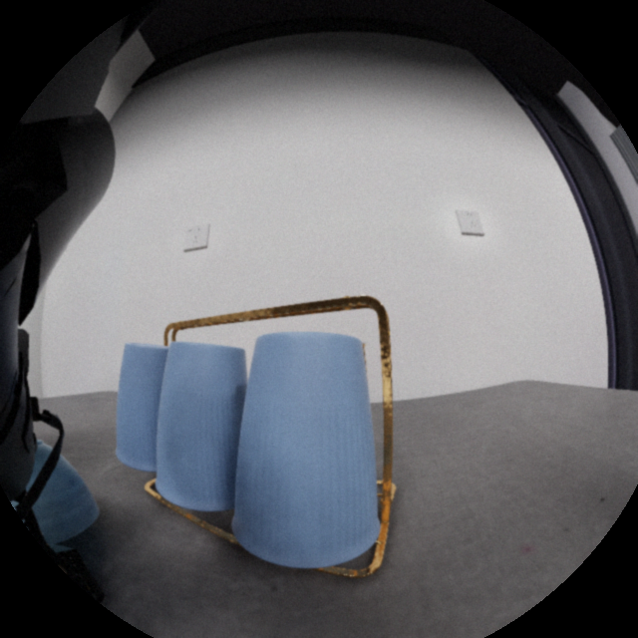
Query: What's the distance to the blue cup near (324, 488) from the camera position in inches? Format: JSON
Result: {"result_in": 3.3}
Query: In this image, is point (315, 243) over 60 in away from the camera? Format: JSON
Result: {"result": false}
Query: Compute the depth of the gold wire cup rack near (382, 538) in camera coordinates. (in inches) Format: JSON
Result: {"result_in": 4.7}
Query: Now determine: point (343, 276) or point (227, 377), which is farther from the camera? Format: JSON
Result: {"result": "point (343, 276)"}
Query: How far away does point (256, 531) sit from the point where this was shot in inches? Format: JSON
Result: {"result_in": 3.1}
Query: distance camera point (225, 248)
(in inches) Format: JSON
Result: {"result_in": 27.0}
